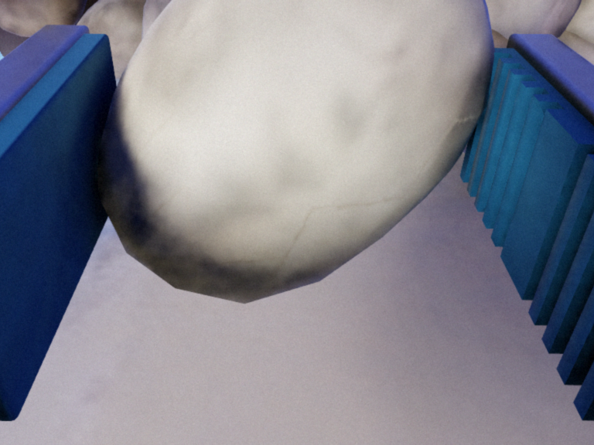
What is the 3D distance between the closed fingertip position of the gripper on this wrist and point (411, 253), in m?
0.173

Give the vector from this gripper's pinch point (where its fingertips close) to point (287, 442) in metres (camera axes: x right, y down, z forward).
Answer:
(-0.003, 0.096, 0.119)

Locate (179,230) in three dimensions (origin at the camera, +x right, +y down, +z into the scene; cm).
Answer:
(-1.3, 0.1, 6.3)

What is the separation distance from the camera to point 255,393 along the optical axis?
21.8cm

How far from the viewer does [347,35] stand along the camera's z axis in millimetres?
61

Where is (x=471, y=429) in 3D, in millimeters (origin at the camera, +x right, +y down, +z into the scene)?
(58, 68, 188)

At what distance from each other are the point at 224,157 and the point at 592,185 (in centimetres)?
3.5

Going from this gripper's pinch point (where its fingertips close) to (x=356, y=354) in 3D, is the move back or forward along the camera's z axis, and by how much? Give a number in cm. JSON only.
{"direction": "forward", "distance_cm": 13.6}

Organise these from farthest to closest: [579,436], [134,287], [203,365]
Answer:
[134,287]
[203,365]
[579,436]

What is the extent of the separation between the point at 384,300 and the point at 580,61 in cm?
17.2

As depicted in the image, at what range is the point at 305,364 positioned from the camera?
22.2cm

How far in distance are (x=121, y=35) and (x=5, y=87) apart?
21.5 centimetres

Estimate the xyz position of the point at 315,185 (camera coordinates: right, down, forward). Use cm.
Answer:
(0.2, -0.4, 6.2)

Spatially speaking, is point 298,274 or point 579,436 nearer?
point 298,274

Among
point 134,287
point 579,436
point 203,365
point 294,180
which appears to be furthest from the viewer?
point 134,287

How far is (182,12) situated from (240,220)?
27mm

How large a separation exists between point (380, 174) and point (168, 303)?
0.216 m

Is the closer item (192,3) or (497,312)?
(192,3)

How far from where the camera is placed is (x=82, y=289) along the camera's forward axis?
28.8 centimetres

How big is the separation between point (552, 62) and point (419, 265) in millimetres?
177

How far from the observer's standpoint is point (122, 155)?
0.211 ft

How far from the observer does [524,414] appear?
187 millimetres

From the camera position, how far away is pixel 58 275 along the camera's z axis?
5.9 centimetres

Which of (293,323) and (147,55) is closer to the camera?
(147,55)

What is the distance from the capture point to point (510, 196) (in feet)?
0.227

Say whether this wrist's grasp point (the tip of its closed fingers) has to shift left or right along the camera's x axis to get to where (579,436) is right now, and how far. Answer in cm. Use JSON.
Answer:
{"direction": "right", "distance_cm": 8.8}

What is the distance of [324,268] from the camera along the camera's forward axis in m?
0.071
